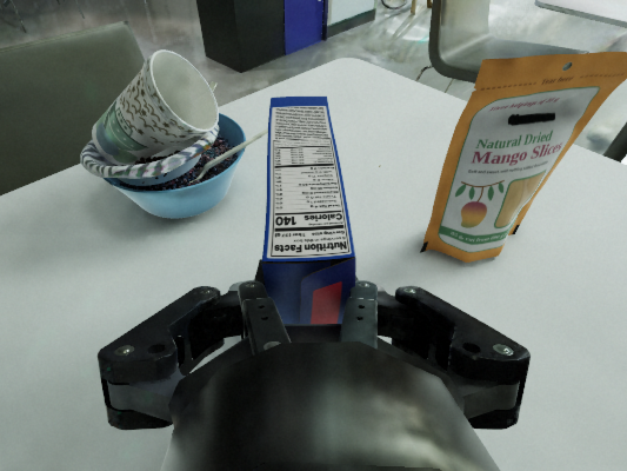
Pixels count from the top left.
please estimate depth for the blue bowl at 215,192

42.5 centimeters.

please estimate depth for the orange packet at 500,115

31.4 centimeters.

please estimate depth for the white patterned paper cup at 131,140

38.0 centimeters.

please estimate depth for the pale utensil handle at 206,166

42.7 centimeters.

please estimate depth for point 60,87

64.7 centimeters.

please estimate depth for point 1,150

62.3 centimeters.

How much distance lies between the pale utensil handle at 206,166 and the orange packet at 500,115, point to point?

30.2 centimeters.

